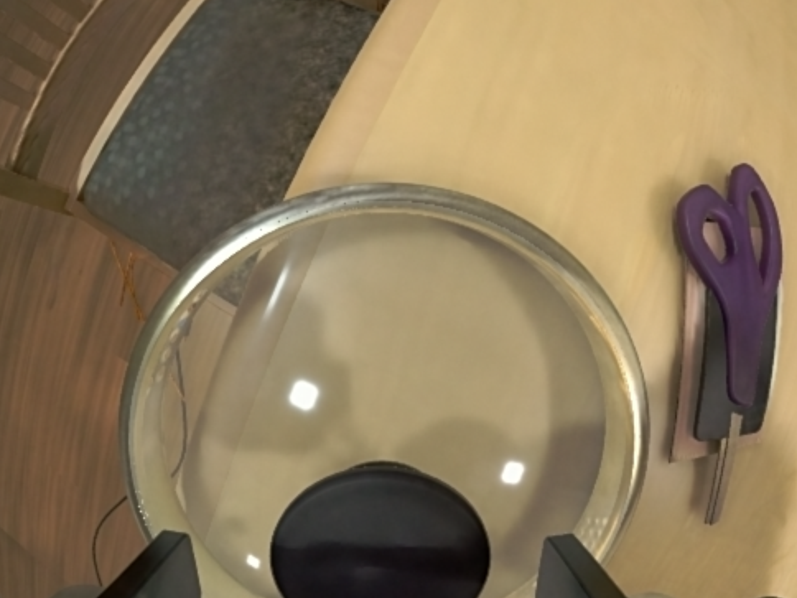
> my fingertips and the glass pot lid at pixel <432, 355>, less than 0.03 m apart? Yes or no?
No
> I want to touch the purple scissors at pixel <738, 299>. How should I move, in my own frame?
0.167 m right; 0.070 m up; 0.049 m forward
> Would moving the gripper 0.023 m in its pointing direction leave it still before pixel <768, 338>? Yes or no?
Yes
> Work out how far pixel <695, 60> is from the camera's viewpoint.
0.161 m
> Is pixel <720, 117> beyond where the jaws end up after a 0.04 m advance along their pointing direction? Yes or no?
Yes
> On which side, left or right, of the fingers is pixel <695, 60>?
Right
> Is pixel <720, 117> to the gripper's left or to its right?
Right
